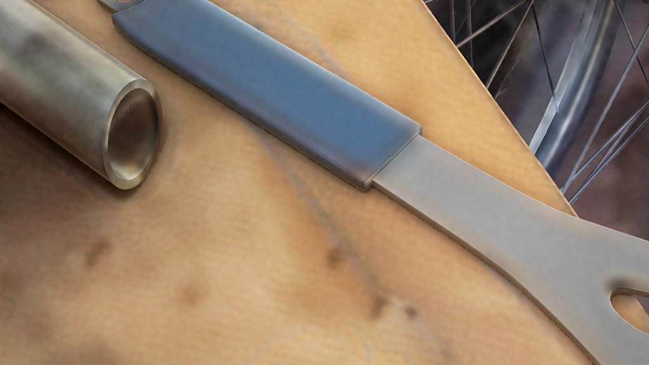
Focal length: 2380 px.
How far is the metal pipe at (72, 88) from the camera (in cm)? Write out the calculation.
True size: about 2.4 cm
Opposite edges: (41, 132), (101, 48)
Size in the image = sqrt((101 - 41)^2 + (132 - 48)^2) = 103 px
Distance from the camera = focal length * true size / size in the image = 2380 * 2.4 / 103 = 55.5 cm
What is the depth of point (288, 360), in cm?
52.8
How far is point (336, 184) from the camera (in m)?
0.555
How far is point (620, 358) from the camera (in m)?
0.519
